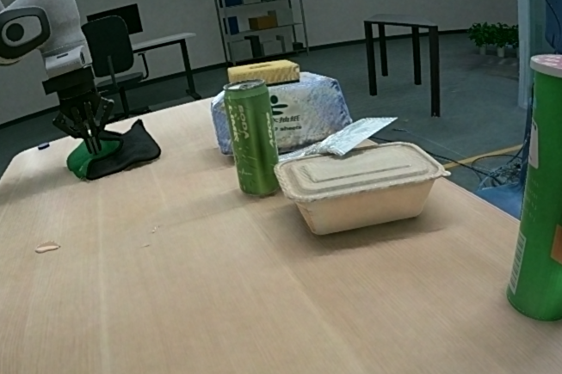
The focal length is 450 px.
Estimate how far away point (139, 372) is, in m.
0.35
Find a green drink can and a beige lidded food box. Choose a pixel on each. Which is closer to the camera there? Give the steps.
Green drink can: at (253, 101), depth ≈ 53.1 cm
Beige lidded food box: at (367, 207), depth ≈ 46.1 cm
Compare the depths: 46.1 < 53.1
Closer: beige lidded food box
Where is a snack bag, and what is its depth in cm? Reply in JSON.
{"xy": [344, 140], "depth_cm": 52.8}
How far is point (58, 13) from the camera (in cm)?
67.5
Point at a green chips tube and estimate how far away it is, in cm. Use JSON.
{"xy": [555, 253], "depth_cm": 27.9}
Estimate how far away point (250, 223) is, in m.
0.54
